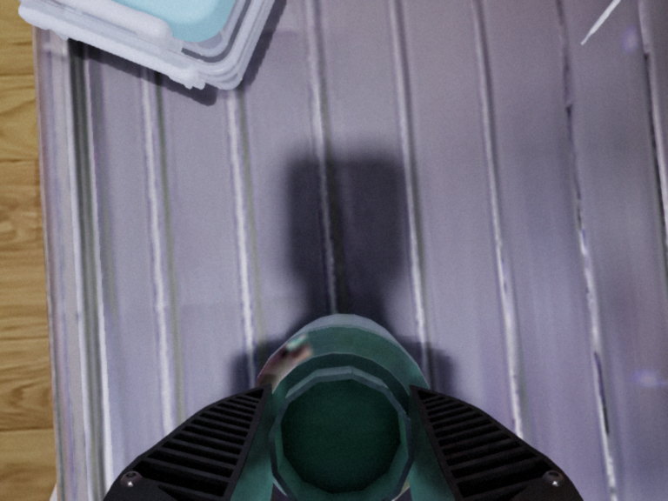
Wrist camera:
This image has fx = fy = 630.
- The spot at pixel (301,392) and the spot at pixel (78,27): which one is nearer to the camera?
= spot at pixel (301,392)
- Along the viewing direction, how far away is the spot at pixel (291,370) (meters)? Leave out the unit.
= 0.164
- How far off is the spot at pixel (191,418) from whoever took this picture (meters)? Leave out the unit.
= 0.140
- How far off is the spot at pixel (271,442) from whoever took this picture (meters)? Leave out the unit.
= 0.146
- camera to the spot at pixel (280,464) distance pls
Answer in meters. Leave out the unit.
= 0.152
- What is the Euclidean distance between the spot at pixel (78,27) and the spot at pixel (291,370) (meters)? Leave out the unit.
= 0.145
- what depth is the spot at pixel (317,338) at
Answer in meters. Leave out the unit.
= 0.173
